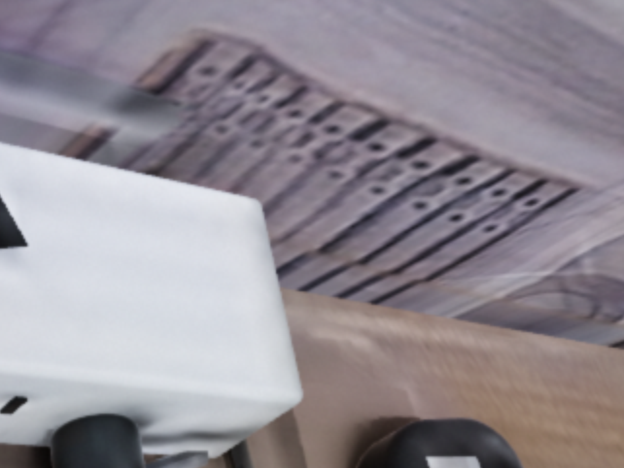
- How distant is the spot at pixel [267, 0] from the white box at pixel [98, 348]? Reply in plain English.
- Approximately 95 mm.
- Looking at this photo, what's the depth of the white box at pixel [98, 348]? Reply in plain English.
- 315 mm, roughly.
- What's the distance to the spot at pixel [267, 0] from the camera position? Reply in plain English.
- About 337 mm from the camera.
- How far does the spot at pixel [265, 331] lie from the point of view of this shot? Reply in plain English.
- Somewhere near 353 mm.
